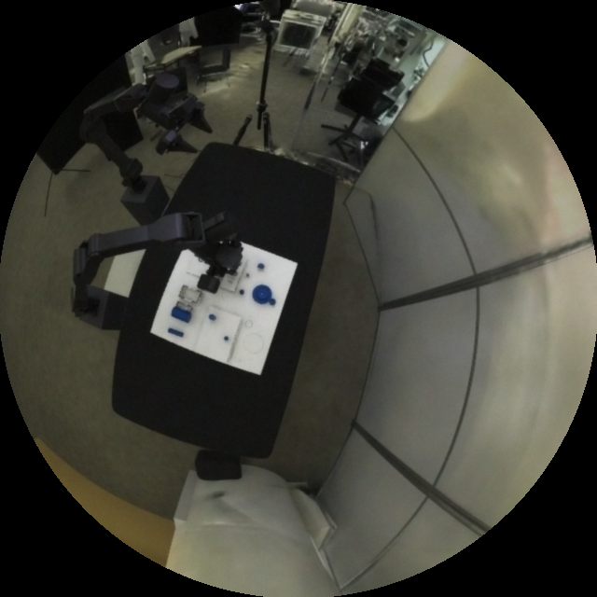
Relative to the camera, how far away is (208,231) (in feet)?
1.31

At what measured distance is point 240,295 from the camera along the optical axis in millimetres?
629

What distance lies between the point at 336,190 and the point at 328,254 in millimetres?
665

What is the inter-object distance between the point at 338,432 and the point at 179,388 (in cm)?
132.5

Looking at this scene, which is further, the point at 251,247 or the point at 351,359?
the point at 351,359

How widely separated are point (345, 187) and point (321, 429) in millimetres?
2108

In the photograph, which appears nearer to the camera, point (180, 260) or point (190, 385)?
point (190, 385)

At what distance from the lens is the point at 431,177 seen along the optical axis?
0.76 meters

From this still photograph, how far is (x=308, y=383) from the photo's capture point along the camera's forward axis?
1381 mm

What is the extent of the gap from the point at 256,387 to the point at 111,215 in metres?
1.86

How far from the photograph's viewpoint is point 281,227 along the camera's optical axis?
0.70 m

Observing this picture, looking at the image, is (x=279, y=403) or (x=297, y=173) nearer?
(x=279, y=403)

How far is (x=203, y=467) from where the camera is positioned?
0.92 m

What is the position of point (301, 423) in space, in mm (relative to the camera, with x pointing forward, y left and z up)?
(1322, -24, -907)

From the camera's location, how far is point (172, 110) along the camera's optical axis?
0.27 metres

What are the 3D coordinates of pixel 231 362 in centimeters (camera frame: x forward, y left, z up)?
(59.1, 20.4, -19.5)

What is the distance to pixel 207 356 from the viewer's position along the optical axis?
56.2cm
